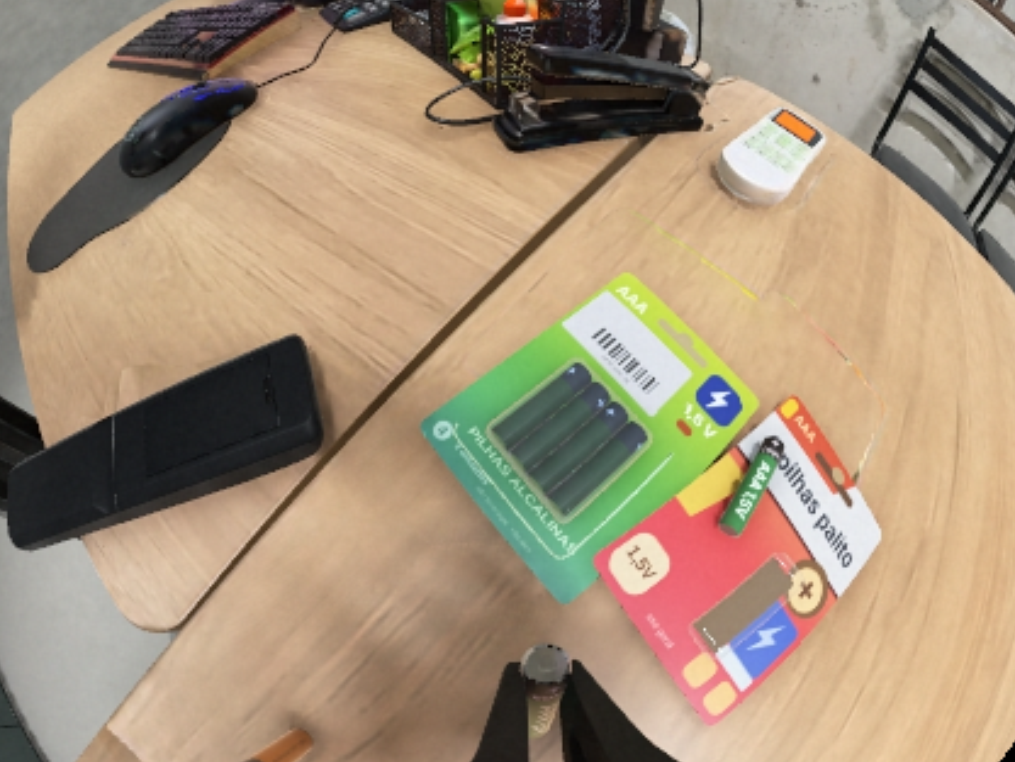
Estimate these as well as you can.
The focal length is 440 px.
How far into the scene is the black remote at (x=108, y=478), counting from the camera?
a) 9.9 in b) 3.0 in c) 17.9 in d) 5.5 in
d)
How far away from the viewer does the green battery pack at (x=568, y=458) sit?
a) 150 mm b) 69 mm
a)
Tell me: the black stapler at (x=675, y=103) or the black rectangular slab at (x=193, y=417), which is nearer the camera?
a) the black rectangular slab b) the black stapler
a)
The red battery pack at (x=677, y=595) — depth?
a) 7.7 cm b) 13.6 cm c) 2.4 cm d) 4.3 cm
b)
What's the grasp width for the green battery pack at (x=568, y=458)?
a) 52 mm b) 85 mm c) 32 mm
b)
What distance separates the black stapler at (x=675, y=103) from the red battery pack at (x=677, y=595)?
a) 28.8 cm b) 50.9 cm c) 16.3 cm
a)
